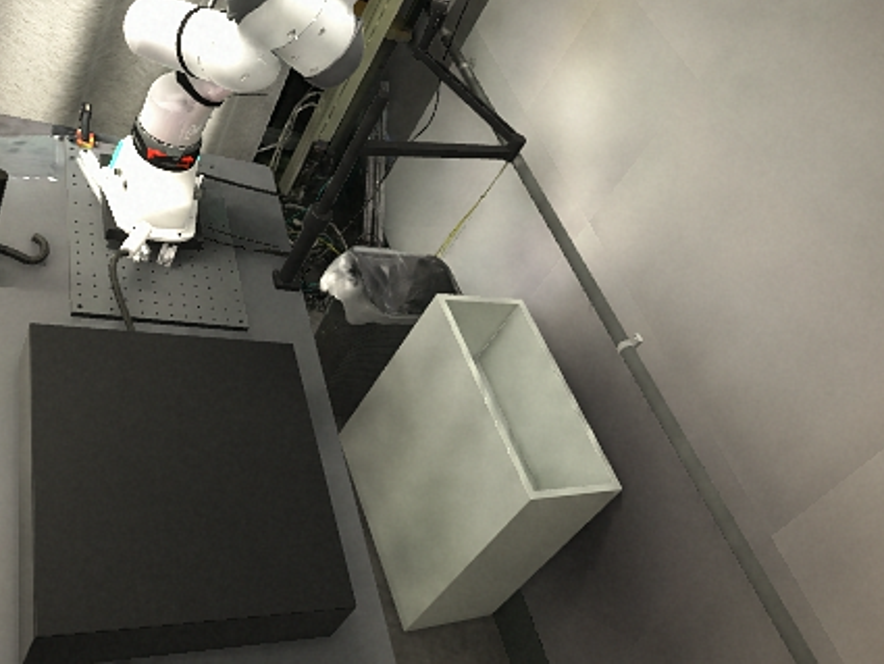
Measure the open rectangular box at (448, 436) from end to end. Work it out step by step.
Real span ≈ 72.2 cm
Edge pixels: (400, 345), (525, 582)
Span in pixels = √((525 - 400)² + (582 - 345)²) = 268 px
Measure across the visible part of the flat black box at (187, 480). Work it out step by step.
Real span ≈ 48.7 cm
Edge pixels: (187, 335), (187, 653)
Span in pixels = 653 - 335 = 318 px
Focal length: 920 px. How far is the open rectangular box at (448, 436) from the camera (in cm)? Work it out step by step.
Depth = focal length × real span / span in pixels = 920 × 72.2 / 268 = 247.9 cm
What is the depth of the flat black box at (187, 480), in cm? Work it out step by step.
Depth = focal length × real span / span in pixels = 920 × 48.7 / 318 = 140.9 cm
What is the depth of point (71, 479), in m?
1.221
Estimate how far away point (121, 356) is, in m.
1.397
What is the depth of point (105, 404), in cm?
132.5
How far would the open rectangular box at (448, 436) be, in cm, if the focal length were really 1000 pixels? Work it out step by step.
Depth = focal length × real span / span in pixels = 1000 × 72.2 / 268 = 269.4 cm
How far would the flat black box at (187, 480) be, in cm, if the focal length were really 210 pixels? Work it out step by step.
Depth = focal length × real span / span in pixels = 210 × 48.7 / 318 = 32.2 cm
